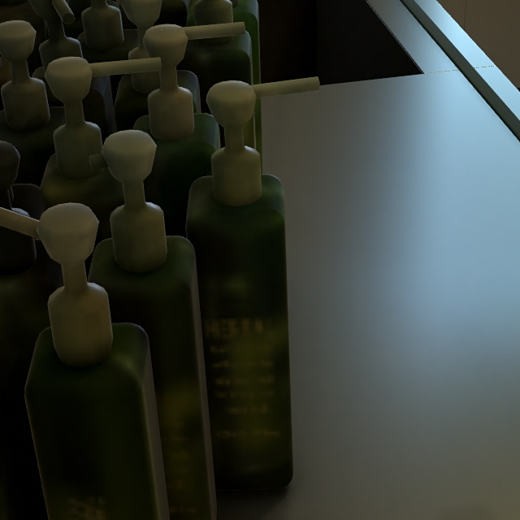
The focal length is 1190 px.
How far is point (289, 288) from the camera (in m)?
0.839
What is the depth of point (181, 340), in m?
0.540
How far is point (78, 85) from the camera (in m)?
0.579
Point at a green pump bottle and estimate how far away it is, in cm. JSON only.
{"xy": [69, 380], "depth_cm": 47.2}
